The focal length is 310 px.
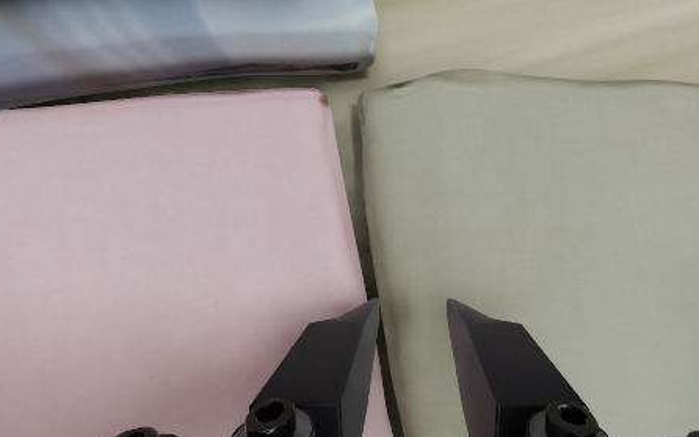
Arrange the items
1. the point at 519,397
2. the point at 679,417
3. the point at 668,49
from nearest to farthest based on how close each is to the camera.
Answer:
the point at 519,397 < the point at 679,417 < the point at 668,49

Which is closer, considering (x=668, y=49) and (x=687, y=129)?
(x=687, y=129)

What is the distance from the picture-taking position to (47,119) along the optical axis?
0.123m

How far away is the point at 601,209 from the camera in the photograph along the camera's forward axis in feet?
0.386

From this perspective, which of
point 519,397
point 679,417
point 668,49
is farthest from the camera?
point 668,49

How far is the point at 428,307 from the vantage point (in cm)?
12.0

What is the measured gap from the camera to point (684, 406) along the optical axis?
4.16 inches

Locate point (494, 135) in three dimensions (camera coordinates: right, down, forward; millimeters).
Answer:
(65, -36, 127)

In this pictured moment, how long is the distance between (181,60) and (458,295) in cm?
14.0

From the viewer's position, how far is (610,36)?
0.160 meters

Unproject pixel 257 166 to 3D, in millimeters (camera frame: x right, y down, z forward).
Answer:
(-30, -18, 122)

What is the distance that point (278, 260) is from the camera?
118mm

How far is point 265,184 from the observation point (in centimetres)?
12.1

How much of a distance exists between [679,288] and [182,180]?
0.204 meters

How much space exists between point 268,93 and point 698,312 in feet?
0.658

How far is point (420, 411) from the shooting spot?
11.5 cm

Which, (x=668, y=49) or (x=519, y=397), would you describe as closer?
(x=519, y=397)

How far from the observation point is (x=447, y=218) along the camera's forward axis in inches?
4.92

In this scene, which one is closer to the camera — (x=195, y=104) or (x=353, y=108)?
(x=195, y=104)

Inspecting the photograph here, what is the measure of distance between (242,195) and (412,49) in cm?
11.2

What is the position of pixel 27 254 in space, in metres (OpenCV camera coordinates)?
(-0.095, 0.012, 0.118)

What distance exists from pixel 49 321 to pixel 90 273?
0.058 ft

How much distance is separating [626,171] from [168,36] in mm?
184
